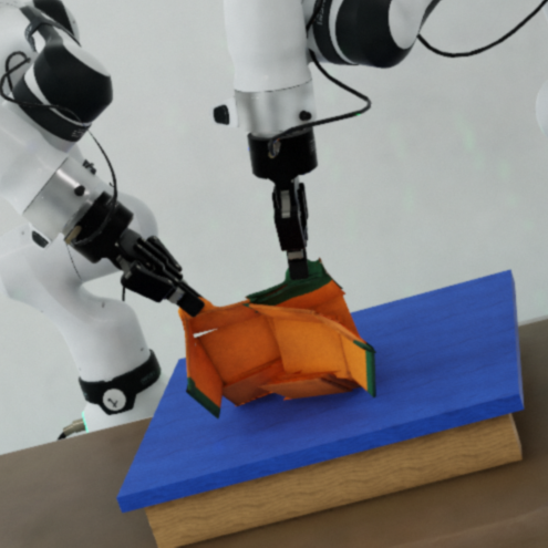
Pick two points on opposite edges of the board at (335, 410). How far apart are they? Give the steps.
Actual span ≈ 47.8 cm
Edge pixels: (132, 462), (520, 363)
Span in pixels = √((520 - 132)² + (462 - 363)²) = 400 px
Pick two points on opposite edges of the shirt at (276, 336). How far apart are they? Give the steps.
Actual span ≈ 20.0 cm
Edge pixels: (186, 348), (355, 326)
Span in pixels = √((355 - 186)² + (348 - 326)²) = 170 px
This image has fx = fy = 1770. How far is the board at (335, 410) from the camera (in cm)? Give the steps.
Distance from the camera = focal length × actual span / span in pixels = 1770 × 47.8 / 400 = 211.5 cm
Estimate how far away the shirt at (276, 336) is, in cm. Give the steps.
Distance from the camera = focal length × actual span / span in pixels = 1770 × 20.0 / 170 = 208.2 cm
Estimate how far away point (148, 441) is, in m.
2.174
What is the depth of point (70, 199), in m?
1.987
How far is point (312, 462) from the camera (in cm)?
199.3
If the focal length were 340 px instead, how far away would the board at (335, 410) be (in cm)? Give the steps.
Distance from the camera = focal length × actual span / span in pixels = 340 × 47.8 / 400 = 40.6 cm
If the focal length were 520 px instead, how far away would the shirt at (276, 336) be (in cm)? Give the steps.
Distance from the camera = focal length × actual span / span in pixels = 520 × 20.0 / 170 = 61.2 cm
